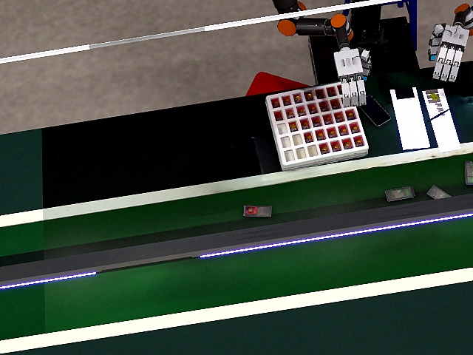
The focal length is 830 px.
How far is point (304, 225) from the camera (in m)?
2.055
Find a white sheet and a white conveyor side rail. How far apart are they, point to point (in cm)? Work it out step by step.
White sheet: at (410, 114), depth ≈ 359.0 cm
White conveyor side rail: at (232, 184), depth ≈ 349.4 cm
Offset in the image plane ≈ 82.4 cm
Depth offset = 359.0 − 349.4 = 9.6 cm
Distance = √(offset in the image plane² + depth offset²) = √(82.4² + 9.6²) = 83.0 cm
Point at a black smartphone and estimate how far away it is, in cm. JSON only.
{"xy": [375, 114], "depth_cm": 359.5}
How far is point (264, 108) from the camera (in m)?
3.671
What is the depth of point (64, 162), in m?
3.620
